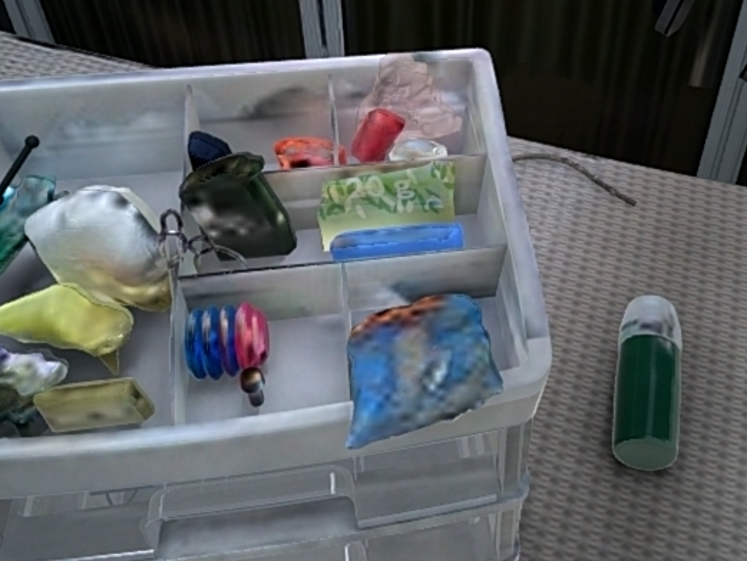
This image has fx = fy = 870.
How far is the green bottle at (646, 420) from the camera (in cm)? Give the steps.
Actual size ≈ 7.6 cm
Endpoints: (644, 469), (650, 334)
Size in pixels = sqrt((650 - 644)^2 + (469 - 334)^2) = 135 px
Distance = focal length * actual size / size in pixels = 870 * 7.6 / 135 = 49.0 cm
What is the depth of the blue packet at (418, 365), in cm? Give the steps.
Actual size ≈ 4.7 cm
Endpoints: (351, 384), (490, 345)
Size in pixels = sqrt((490 - 351)^2 + (384 - 345)^2) = 144 px
Distance = focal length * actual size / size in pixels = 870 * 4.7 / 144 = 28.4 cm
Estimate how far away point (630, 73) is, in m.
0.911
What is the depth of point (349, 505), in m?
0.342
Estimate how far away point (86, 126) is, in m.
0.361
